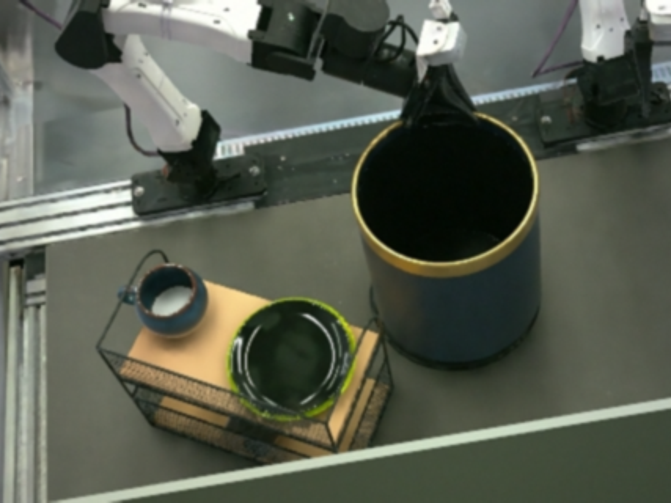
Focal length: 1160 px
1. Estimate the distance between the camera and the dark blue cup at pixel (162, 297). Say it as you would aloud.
One hundred forty-seven centimetres
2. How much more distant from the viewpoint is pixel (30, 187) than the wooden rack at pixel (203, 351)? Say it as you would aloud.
Thirty-seven centimetres
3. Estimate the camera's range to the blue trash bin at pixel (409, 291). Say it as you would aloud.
One hundred forty centimetres
